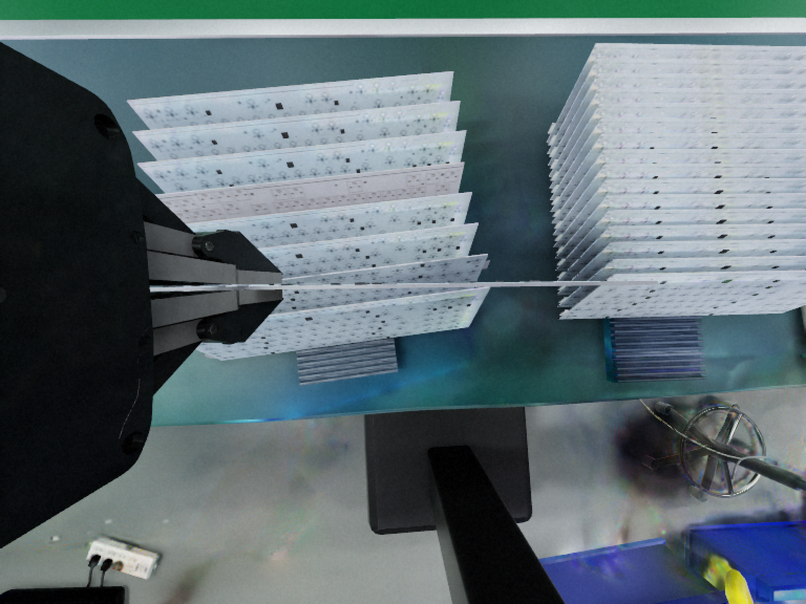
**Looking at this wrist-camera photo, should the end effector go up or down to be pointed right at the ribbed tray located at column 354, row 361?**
I'd say down.

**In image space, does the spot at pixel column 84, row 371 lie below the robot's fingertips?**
Yes.

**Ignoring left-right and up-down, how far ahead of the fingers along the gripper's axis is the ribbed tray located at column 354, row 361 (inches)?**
I'd say 10.3 inches.

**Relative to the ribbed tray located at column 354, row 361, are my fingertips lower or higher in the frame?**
In the frame, the fingertips appear higher than the ribbed tray located at column 354, row 361.

